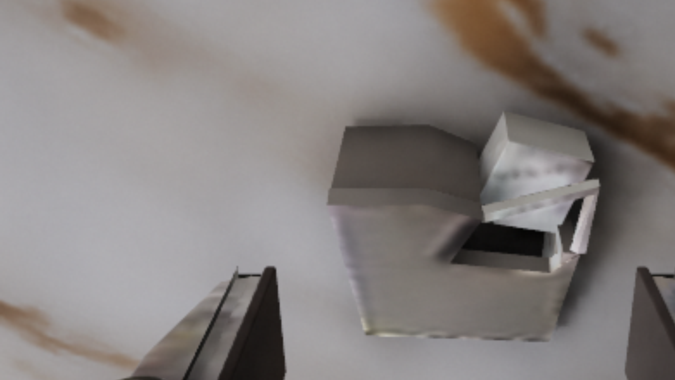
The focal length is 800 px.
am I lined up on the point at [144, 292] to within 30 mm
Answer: No.
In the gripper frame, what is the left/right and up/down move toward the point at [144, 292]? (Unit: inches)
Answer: 3.0 in to the left; 1.3 in down.
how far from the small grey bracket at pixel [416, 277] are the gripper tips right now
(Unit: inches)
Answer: Approximately 1.6 in.
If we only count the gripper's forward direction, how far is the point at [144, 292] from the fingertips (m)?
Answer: Approximately 0.059 m.
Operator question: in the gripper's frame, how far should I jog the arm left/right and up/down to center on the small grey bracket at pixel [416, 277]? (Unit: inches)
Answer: 0.3 in to the left; 0.6 in down.
